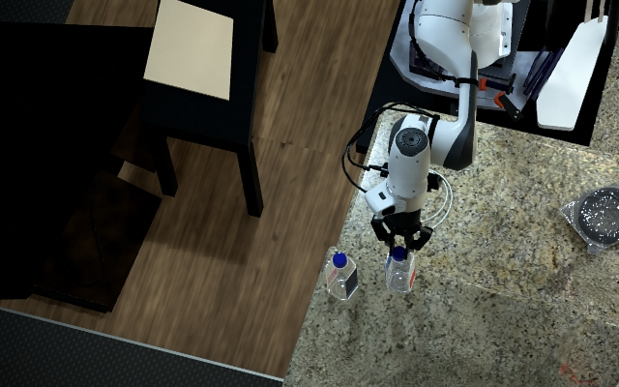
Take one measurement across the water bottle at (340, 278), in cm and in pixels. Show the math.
True size ≈ 7.1 cm
Endpoints: (326, 280), (357, 277)
Apparent size = √((357 − 326)² + (280 − 277)²) = 31 px
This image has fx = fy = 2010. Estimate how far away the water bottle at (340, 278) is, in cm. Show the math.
Depth = focal length × true size ÷ apparent size = 2010 × 7.1 ÷ 31 = 460.4 cm
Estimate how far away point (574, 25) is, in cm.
587.9
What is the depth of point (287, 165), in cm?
584.2
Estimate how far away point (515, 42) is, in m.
5.068
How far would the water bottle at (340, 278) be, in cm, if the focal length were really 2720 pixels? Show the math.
Depth = focal length × true size ÷ apparent size = 2720 × 7.1 ÷ 31 = 623.0 cm
